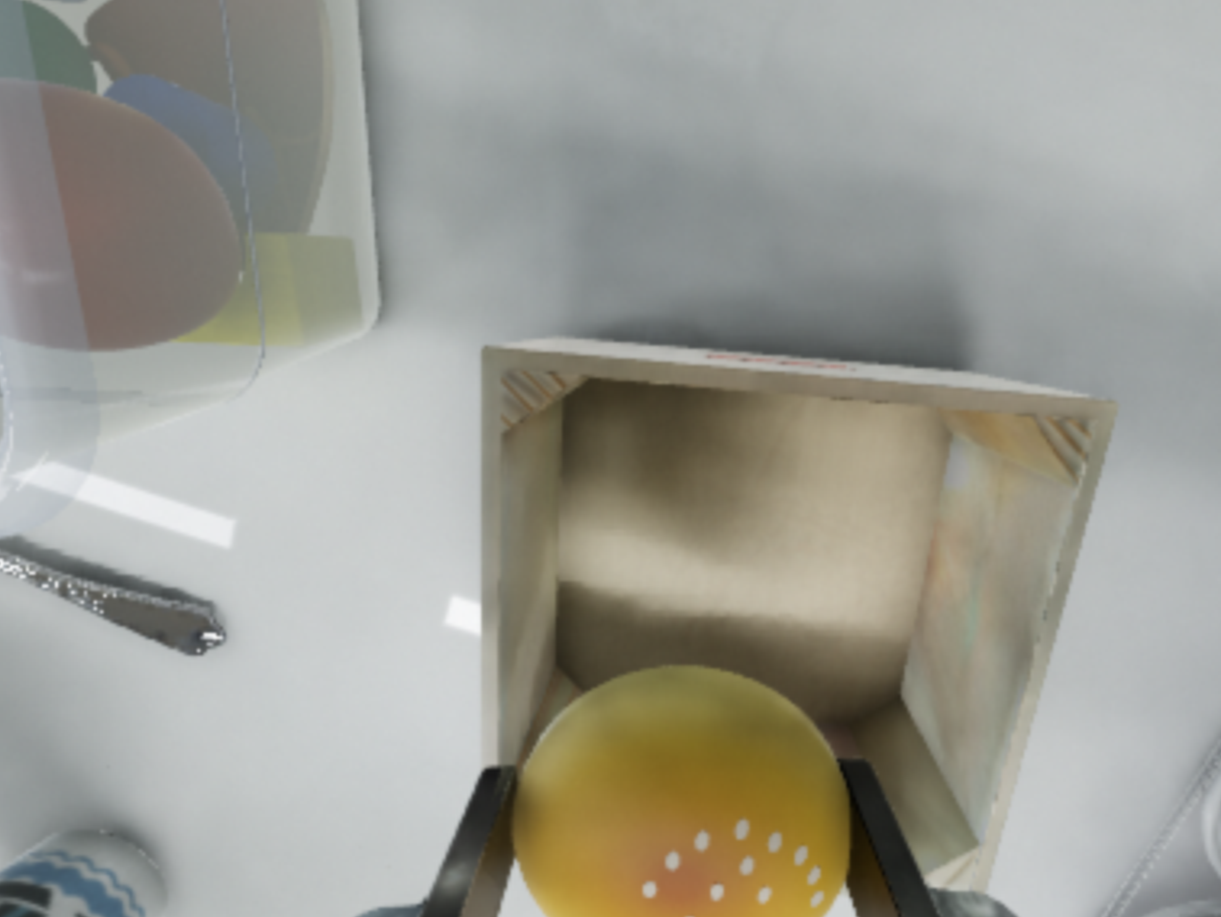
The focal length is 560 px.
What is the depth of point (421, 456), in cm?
19.0
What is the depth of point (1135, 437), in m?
0.177
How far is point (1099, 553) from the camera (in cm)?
18.7
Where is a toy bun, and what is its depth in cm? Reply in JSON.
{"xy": [654, 766], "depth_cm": 10.0}
